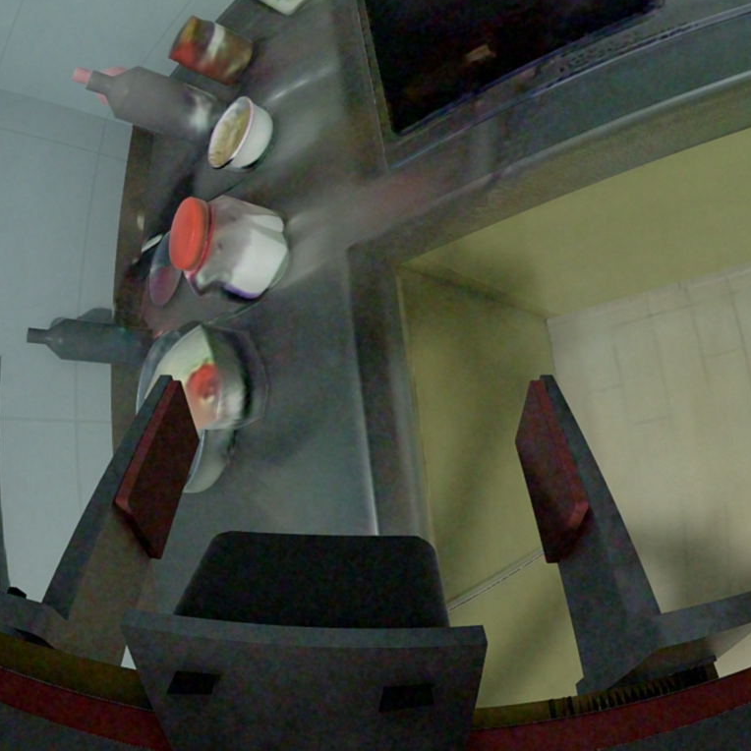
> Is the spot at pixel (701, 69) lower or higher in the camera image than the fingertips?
In the camera image, the spot at pixel (701, 69) appears higher than the fingertips.
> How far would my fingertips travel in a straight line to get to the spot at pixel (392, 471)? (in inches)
I'd put it at 14.8 inches.
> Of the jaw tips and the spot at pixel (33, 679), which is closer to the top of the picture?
The jaw tips are closer to the top edge than the spot at pixel (33, 679).
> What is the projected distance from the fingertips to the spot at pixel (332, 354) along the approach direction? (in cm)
Approximately 32.7 centimeters.
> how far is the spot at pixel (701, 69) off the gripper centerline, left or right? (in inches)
10.3 inches to the right, more or less.
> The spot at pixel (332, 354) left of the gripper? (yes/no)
Yes
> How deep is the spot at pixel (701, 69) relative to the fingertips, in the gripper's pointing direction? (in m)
0.265 meters.
